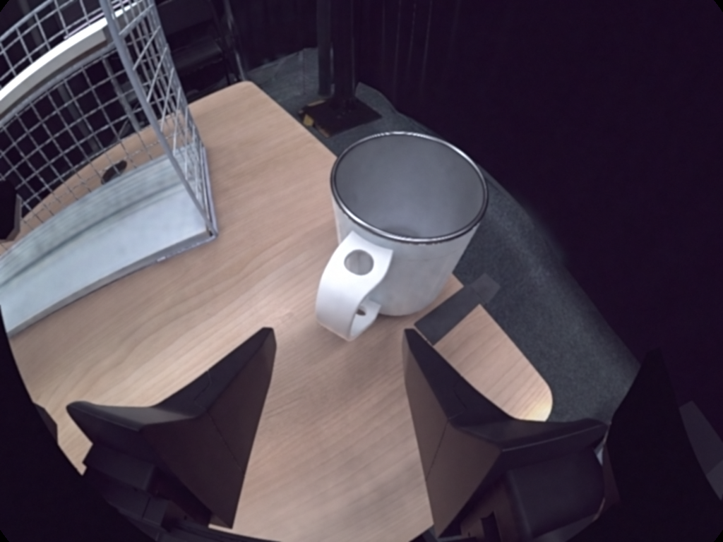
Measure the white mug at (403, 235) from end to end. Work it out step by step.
Physical size ≈ 12.0 cm
Endpoints: (395, 315), (415, 132)
Apparent size = √((415 - 395)² + (315 - 132)²) = 184 px
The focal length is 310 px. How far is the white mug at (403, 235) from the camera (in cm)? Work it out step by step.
Depth = focal length · physical size / apparent size = 310 · 12.0 / 184 = 20.2 cm
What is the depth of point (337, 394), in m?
0.194
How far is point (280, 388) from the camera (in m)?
0.195
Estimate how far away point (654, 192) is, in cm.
48.4
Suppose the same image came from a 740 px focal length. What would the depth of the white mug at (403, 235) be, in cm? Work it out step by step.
Depth = focal length · physical size / apparent size = 740 · 12.0 / 184 = 48.3 cm
